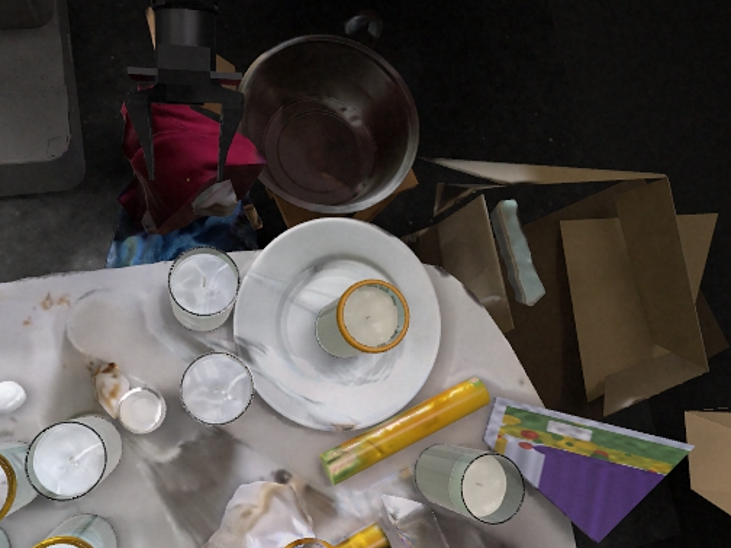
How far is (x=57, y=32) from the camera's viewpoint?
1.304 m

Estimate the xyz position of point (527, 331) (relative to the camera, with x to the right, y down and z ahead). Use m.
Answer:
(0.373, 0.133, 1.577)

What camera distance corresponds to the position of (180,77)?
547 millimetres

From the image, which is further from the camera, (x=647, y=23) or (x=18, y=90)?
(x=647, y=23)

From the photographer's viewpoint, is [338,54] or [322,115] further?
[322,115]

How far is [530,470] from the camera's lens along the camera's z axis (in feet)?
2.683

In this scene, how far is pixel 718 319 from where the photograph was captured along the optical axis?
185.7 cm

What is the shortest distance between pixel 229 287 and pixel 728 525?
1626 millimetres

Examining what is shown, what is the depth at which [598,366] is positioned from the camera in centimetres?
146.2

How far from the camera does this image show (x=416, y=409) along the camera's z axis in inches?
31.28

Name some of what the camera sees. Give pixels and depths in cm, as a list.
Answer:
- metal pot (340,134): 128.4 cm
- plain candle jar (196,290): 67.6 cm
- yellow roll (387,432): 77.4 cm
- white egg (9,402): 68.6 cm
- purple green packaging (573,460): 82.6 cm

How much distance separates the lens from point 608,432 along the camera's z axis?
0.841 meters

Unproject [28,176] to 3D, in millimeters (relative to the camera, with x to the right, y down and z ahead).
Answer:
(-676, -196, 1313)

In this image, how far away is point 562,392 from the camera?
1571 millimetres

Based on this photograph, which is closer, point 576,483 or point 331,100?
point 576,483

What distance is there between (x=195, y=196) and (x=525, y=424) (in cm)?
50.8

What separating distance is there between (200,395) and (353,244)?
0.265m

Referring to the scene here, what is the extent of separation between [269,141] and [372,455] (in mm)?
685
